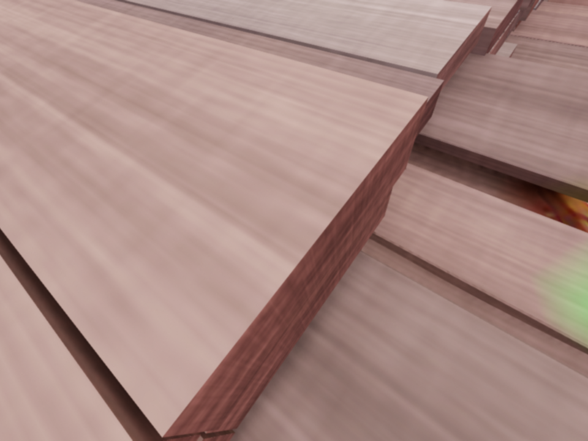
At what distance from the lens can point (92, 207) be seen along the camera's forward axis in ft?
0.30

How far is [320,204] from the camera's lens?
85 mm

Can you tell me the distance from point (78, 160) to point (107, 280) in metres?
0.06

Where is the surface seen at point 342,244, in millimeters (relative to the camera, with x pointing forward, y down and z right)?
(105, 9, 17)

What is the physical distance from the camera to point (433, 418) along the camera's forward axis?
12.2 cm

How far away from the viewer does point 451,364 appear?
13.5cm

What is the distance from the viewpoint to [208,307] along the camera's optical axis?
7.1 centimetres

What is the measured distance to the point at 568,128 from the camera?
0.27 m

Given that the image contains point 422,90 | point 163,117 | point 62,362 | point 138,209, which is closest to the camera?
point 62,362

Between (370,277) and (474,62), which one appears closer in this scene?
(370,277)

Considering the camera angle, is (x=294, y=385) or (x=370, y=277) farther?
(x=370, y=277)

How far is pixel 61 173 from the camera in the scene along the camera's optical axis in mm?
104

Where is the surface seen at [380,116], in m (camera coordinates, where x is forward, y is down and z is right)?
(0.103, -0.036, 0.029)

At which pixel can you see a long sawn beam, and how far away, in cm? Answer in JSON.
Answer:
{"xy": [179, 147], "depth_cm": 10.5}

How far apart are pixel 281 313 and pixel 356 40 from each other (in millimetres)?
290

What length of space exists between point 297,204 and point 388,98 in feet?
0.18

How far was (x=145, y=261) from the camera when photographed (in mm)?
80

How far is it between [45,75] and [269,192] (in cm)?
15.4
